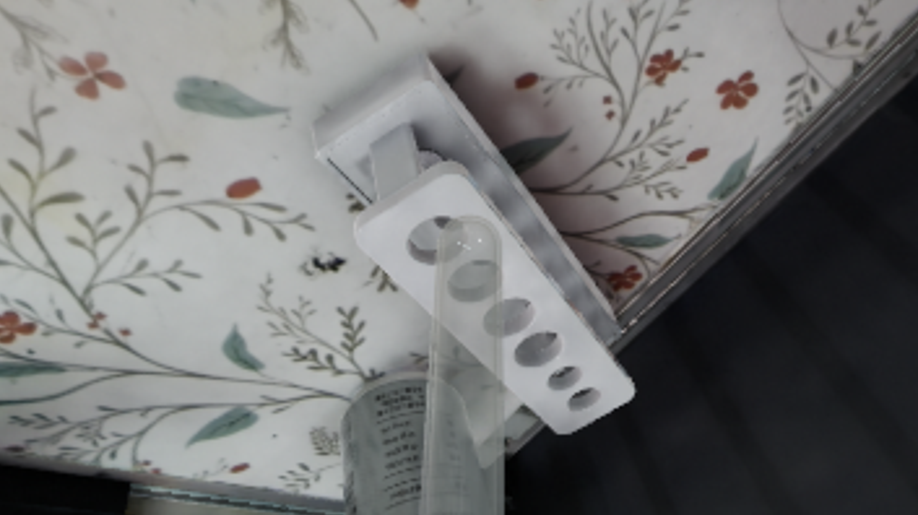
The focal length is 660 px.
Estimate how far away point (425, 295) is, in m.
0.20
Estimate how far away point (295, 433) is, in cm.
30.1
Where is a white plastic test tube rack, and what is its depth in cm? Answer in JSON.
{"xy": [396, 162], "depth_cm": 18.9}
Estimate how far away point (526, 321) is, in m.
0.22
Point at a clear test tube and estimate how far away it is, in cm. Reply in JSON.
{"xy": [461, 513], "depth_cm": 9.1}
